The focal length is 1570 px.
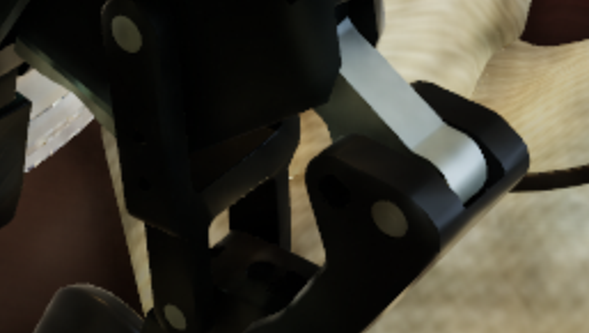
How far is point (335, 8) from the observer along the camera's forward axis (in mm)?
232

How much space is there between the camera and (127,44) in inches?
9.31

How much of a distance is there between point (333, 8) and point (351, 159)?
0.022 m

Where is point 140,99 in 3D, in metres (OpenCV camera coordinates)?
(-0.024, -0.010, 0.241)

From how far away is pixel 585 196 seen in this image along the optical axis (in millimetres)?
329

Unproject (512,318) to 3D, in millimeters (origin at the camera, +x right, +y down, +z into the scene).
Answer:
(45, 31, 323)

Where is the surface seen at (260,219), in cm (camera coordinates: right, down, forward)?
(-0.6, 0.9, 27.9)

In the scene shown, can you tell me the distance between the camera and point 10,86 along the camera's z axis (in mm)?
301

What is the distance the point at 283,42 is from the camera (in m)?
0.225

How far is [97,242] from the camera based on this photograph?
372 mm

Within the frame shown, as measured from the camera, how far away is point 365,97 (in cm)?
22.9

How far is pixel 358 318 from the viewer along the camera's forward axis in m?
0.239

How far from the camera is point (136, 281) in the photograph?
0.367 metres
